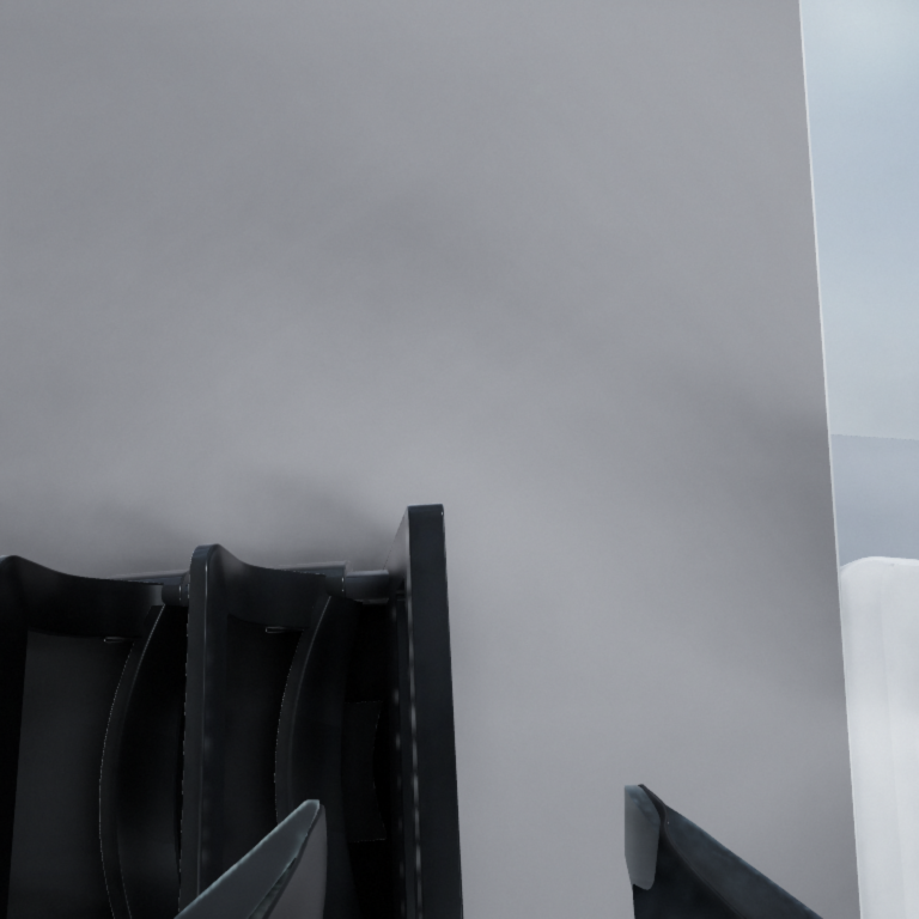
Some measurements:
I need the distance between the fingertips and the surface at (x=344, y=455). Use millimeters. Answer in JSON.
Answer:
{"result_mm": 169}
With respect to the gripper, is the surface at (x=680, y=369) located on the left or on the right? Answer in JSON.
Answer:
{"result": "right"}
Check the distance from my fingertips to the surface at (x=789, y=236). Use millimeters. Answer in JSON.
Answer:
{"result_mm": 254}
How far must you still advance to be level with the surface at (x=680, y=369)? Use millimeters. Answer in JSON.
Answer:
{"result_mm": 178}
For the hand to aim right at the surface at (x=680, y=369), up or down according to its camera? Answer in JSON.
Answer:
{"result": "up"}
